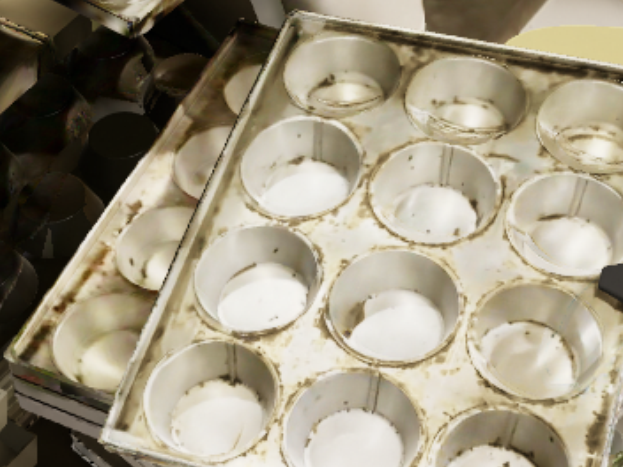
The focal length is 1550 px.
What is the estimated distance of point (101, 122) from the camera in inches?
47.19

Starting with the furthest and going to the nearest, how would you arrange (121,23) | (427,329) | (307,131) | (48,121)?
(48,121), (307,131), (427,329), (121,23)

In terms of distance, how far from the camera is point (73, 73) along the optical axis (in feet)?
4.164

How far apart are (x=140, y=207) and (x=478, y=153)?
0.236m

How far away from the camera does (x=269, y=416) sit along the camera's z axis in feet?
2.804

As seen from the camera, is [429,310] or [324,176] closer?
[429,310]

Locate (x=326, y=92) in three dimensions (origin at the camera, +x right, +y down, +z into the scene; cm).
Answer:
(1.0, -9.3, 101.6)

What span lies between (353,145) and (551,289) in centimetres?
15.8

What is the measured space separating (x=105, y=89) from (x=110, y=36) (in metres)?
0.045

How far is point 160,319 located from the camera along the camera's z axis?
88.8 centimetres

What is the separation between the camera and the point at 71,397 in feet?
3.085

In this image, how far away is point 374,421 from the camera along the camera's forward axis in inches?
34.24

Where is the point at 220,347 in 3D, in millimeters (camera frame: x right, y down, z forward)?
(-52, 65, 880)

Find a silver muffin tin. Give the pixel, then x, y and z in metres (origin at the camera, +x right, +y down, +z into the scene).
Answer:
[328,363], at (0.009, 0.072, 0.863)

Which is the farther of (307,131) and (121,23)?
(307,131)

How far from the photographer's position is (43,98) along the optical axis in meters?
1.219

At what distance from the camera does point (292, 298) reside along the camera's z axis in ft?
3.026

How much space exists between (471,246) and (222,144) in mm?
253
